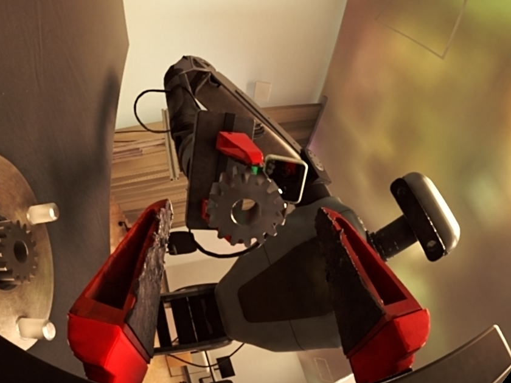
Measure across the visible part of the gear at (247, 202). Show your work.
Real size ≈ 4.6 cm
Edges: (233, 246), (258, 171)
Size in pixels = √((258 − 233)² + (246 − 171)²) = 79 px
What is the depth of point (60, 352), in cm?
12.6
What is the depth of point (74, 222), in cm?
24.4
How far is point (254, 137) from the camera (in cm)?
27.4
